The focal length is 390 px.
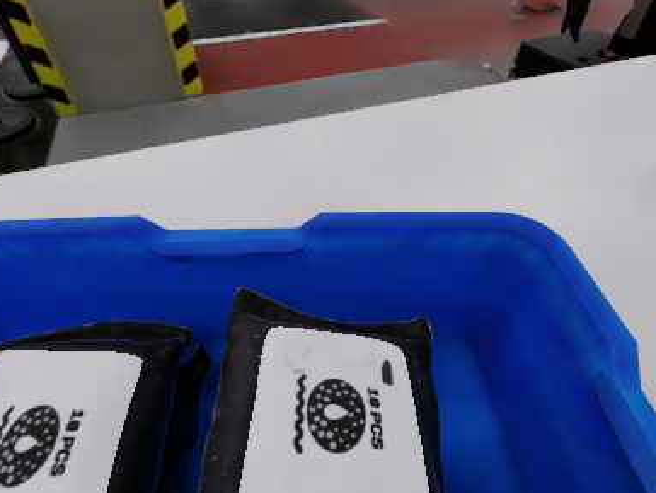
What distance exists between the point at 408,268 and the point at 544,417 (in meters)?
0.09

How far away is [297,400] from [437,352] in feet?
0.40

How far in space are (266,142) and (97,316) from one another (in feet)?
0.76

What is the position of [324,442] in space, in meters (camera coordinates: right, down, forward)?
(-0.001, 0.056, 0.119)

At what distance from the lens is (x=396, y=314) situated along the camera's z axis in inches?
8.67

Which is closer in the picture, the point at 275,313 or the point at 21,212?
the point at 275,313

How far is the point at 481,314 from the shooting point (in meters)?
0.21

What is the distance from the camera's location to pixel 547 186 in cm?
33.3

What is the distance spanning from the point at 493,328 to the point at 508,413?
1.59 inches

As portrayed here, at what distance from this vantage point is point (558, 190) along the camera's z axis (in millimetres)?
330

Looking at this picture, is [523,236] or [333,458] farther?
[523,236]

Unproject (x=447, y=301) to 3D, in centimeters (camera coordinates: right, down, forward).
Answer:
(6.5, 2.8, 21.3)

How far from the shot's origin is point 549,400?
16.7 centimetres

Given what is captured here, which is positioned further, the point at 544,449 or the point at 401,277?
the point at 401,277

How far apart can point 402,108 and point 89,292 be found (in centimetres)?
36.0

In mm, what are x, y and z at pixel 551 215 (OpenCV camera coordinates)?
(178, -27, 308)

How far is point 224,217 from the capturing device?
1.014 ft

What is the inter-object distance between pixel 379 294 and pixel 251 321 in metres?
0.08

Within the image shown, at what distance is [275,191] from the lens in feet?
1.08

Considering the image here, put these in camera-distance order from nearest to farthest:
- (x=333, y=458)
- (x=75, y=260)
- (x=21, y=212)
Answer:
(x=333, y=458)
(x=75, y=260)
(x=21, y=212)

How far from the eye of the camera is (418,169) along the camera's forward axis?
0.35 metres

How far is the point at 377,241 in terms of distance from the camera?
192 millimetres

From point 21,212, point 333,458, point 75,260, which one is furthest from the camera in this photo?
point 21,212
